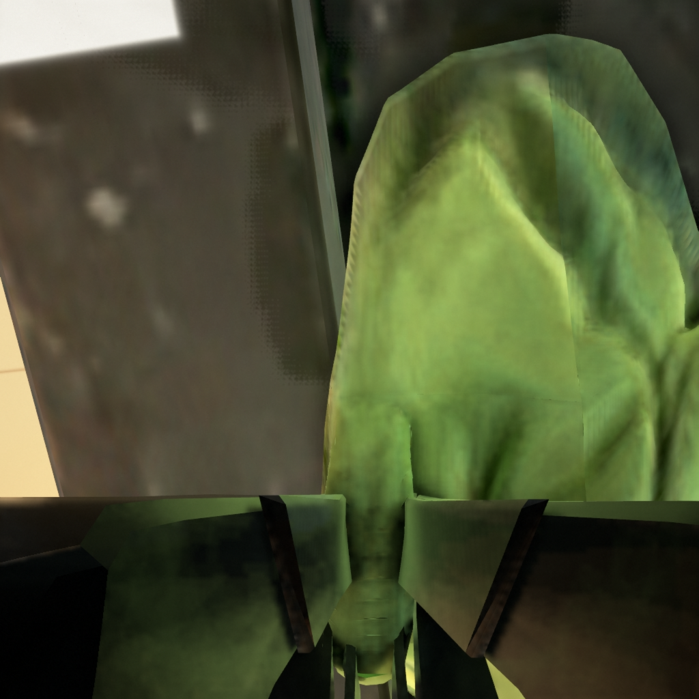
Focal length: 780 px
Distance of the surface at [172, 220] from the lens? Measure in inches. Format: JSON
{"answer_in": 4.1}
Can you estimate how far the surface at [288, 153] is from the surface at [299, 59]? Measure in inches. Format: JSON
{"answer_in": 0.5}
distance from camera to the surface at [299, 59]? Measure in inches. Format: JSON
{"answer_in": 3.8}
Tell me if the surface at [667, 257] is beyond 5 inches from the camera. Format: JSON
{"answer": false}
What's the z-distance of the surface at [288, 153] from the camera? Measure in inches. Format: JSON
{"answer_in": 3.9}
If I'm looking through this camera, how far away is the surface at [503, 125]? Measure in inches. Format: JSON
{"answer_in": 3.0}
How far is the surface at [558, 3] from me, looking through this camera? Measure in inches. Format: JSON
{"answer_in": 4.2}
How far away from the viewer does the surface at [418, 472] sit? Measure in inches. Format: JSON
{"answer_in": 3.5}
